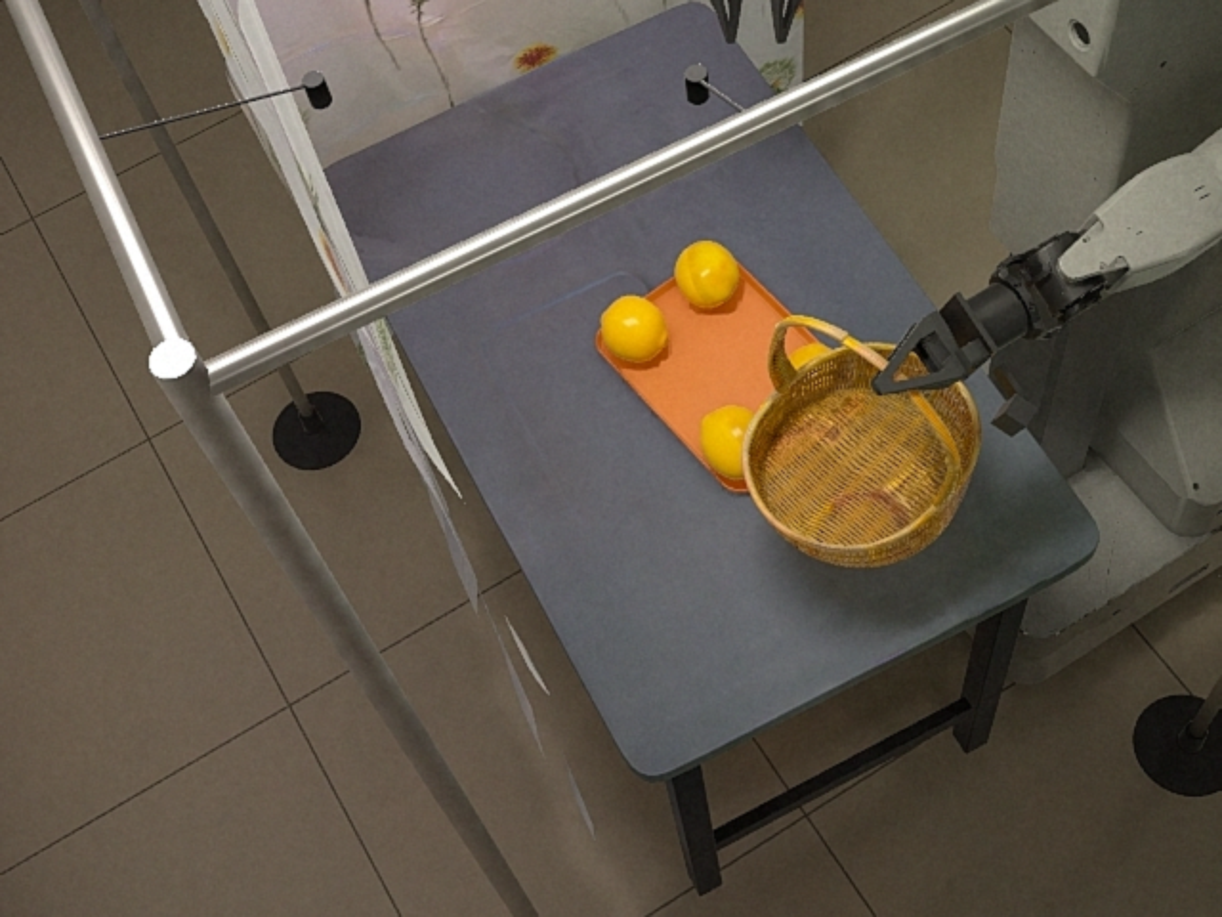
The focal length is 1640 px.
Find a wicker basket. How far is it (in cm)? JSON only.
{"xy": [758, 438], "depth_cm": 178.6}
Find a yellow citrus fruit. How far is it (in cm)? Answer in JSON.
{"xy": [632, 323], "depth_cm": 196.8}
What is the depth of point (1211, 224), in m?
1.535
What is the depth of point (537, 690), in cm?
263.5
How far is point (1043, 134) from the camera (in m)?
1.785
